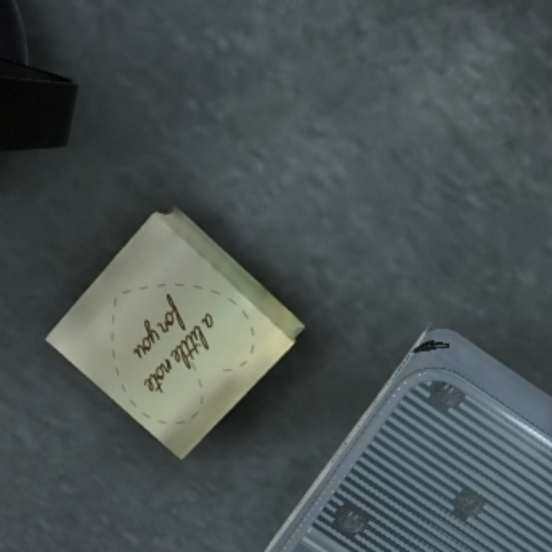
**How wide does the hand have to open to take the cream square block at (194, 352) in mm? Format: JSON**
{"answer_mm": 50}

